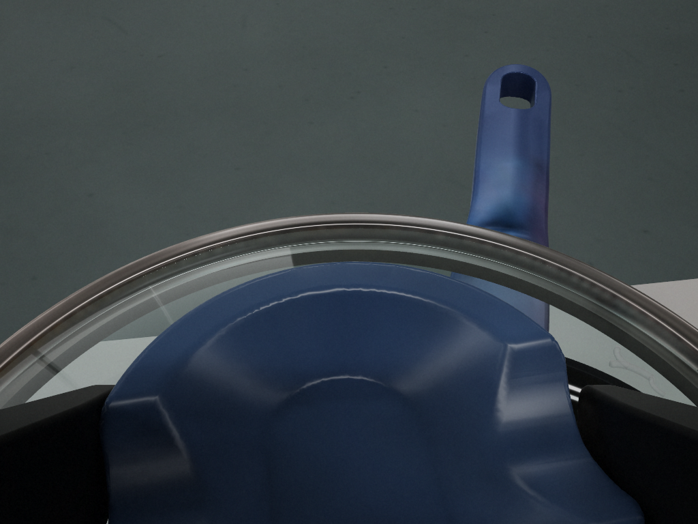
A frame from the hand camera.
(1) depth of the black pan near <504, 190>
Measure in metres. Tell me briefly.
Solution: The camera sees the black pan near <504, 190> at a depth of 0.256 m.
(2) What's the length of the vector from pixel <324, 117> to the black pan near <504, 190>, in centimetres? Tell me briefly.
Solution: The distance from pixel <324, 117> to the black pan near <504, 190> is 159.1 cm.
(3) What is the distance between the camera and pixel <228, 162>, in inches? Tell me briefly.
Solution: The camera is separated from pixel <228, 162> by 65.4 in.
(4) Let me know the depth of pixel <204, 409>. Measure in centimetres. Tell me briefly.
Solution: From the lens, pixel <204, 409> is about 8.3 cm away.
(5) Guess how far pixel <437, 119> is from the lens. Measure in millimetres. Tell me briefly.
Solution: Pixel <437, 119> lies at roughly 1796 mm from the camera.
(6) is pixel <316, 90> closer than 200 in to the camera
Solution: Yep.
